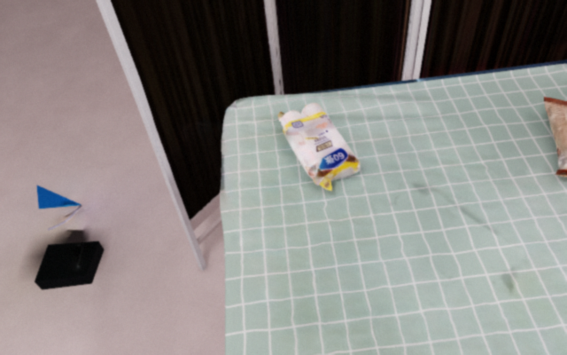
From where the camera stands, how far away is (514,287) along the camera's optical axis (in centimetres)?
76.3

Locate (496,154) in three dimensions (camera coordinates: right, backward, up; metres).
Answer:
(0.415, -0.951, 0.044)

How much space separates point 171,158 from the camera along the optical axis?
1322 millimetres

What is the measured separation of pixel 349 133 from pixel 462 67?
0.442 metres

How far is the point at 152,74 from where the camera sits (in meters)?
1.147

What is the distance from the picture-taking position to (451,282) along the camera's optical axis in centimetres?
77.7

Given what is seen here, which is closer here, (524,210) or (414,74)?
(524,210)

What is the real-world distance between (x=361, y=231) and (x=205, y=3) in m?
0.695

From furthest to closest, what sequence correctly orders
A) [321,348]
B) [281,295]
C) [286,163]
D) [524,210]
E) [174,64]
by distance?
[174,64] → [286,163] → [524,210] → [281,295] → [321,348]

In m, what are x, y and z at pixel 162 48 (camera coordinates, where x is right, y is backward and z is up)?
(-0.282, -1.137, 0.300)

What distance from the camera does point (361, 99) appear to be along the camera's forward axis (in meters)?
1.084

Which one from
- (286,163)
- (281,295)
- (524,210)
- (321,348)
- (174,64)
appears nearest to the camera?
(321,348)

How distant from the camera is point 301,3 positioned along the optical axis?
130.7 cm

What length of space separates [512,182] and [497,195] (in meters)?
0.047

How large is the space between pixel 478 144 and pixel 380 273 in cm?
36.7

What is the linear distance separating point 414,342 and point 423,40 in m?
0.729

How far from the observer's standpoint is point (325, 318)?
2.478 ft

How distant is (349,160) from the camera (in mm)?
912

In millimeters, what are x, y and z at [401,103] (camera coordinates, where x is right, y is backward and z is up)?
(258, -1064, 161)

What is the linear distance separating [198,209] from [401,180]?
78.3 centimetres

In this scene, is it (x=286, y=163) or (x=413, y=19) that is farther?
(x=413, y=19)

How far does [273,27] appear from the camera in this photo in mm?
1422

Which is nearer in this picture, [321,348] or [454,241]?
[321,348]
